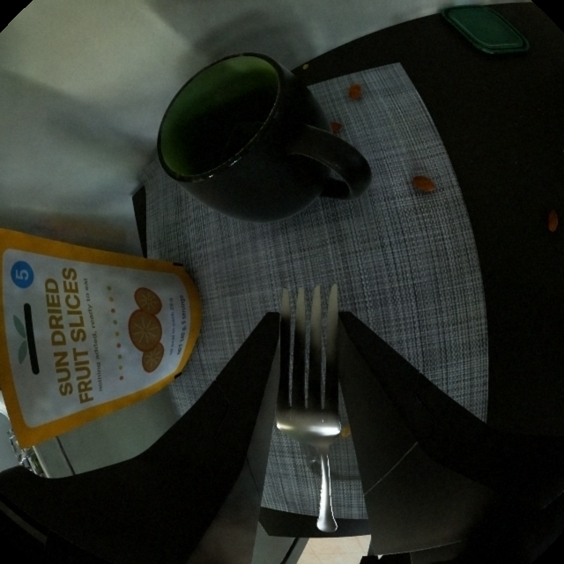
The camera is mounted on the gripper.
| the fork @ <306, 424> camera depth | 0.076m. |
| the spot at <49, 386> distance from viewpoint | 0.118m. |
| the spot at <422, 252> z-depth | 0.172m. |
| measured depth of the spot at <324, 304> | 0.202m. |
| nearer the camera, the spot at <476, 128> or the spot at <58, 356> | The spot at <58, 356>. |
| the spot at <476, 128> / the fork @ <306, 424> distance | 0.246m. |
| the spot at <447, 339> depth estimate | 0.164m. |
